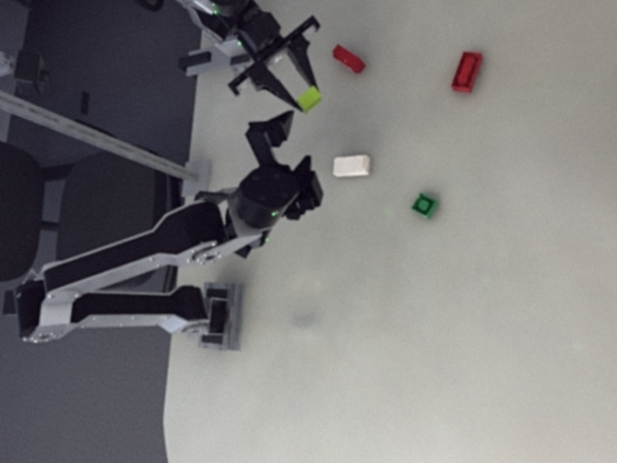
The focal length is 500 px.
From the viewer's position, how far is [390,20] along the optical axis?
95.6 cm

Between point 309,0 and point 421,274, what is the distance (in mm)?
634

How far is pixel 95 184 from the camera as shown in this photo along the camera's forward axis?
169.1cm

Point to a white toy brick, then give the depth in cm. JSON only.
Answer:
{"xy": [361, 166], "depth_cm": 89.9}

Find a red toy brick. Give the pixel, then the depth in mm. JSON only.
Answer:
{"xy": [356, 66], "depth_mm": 944}

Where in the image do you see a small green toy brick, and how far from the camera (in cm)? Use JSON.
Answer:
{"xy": [428, 203], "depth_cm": 83.0}

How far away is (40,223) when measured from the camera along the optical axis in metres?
1.653

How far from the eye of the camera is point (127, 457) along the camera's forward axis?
79.61 inches

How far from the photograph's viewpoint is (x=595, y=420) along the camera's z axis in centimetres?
68.8

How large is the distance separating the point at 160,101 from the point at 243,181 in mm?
1946

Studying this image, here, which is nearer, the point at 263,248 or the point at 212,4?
the point at 212,4

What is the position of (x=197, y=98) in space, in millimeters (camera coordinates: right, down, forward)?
(-260, -313, 1165)

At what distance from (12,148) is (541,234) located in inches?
62.75

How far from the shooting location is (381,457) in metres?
0.814

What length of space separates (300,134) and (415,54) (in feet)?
0.866

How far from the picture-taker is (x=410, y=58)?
92.1cm

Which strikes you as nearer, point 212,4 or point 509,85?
point 212,4

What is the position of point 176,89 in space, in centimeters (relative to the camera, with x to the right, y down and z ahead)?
(-60.9, -65.3, 228.7)

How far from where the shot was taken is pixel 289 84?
1.044m

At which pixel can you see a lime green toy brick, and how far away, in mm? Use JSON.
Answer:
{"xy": [306, 100], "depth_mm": 735}

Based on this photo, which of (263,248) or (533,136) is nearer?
(533,136)
